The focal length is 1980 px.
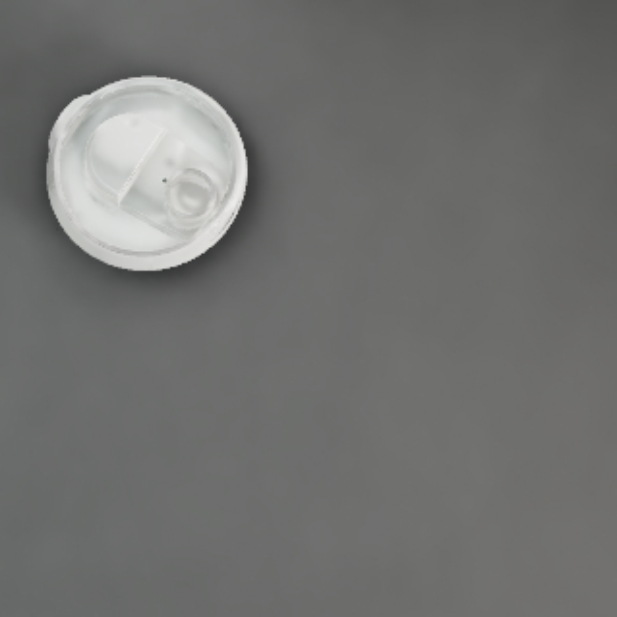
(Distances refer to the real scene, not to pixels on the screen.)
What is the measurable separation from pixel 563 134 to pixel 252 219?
153 millimetres

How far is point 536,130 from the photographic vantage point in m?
0.93

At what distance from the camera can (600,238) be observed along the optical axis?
93.0cm

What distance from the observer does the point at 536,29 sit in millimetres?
938

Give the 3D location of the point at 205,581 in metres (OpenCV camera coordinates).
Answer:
(-0.046, 0.121, 0.886)

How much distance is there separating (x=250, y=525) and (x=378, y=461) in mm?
65

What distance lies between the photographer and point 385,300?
0.91 meters

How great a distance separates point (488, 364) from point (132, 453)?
6.63 inches

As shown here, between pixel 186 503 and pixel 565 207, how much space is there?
22.4cm

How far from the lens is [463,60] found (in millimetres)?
931

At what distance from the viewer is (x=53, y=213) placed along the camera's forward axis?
2.935 ft

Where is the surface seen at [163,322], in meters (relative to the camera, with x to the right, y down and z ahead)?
(-0.066, 0.006, 0.896)

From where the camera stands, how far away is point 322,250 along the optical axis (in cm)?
91.1

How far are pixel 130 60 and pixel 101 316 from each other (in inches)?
4.71

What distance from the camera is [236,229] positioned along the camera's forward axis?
906 mm

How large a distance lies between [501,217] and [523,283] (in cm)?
3.2

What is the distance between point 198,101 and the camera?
2.952 feet

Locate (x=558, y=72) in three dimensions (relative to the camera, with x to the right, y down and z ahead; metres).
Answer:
(0.118, -0.111, 0.937)
